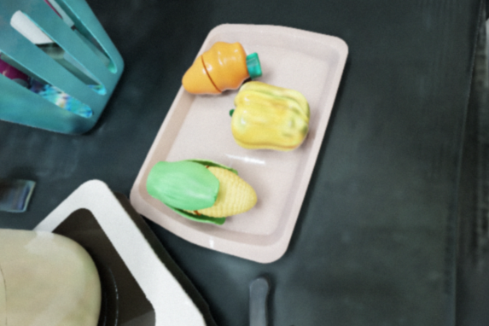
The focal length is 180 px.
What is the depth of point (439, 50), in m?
0.166
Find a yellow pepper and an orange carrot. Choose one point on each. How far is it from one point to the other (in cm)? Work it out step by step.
Yellow pepper: pixel (282, 118), depth ~ 12.1 cm
Orange carrot: pixel (220, 61), depth ~ 14.9 cm
Offset in the image plane ~ 7.7 cm
Depth offset = 14.9 - 12.1 = 2.8 cm
Straight-line distance = sqrt(offset in the image plane**2 + depth offset**2) = sqrt(7.7**2 + 2.8**2) = 8.2 cm
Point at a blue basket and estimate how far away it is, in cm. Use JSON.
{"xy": [62, 97], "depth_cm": 21.6}
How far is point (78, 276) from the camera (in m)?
0.107
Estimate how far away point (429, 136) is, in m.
0.149
